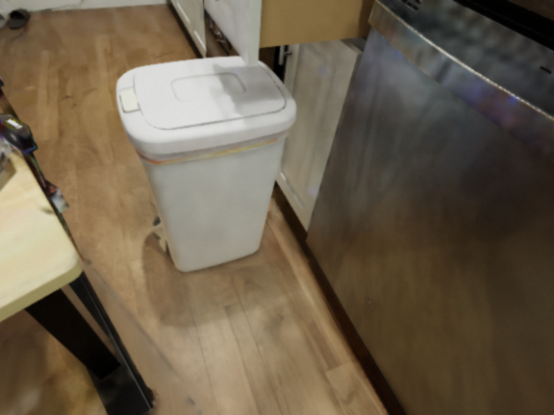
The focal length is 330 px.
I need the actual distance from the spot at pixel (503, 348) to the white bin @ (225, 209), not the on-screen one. 64.2 centimeters
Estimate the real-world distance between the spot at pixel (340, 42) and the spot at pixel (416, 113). 25.4 centimeters
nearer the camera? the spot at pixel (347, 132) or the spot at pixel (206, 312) the spot at pixel (347, 132)
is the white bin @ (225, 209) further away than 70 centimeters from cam yes
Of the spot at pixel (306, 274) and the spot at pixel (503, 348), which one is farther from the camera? the spot at pixel (306, 274)
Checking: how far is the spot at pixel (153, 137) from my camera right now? 64.3 centimeters
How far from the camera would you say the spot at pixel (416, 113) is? 56.4 centimeters
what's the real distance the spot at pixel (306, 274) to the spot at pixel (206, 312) 35.4 centimeters
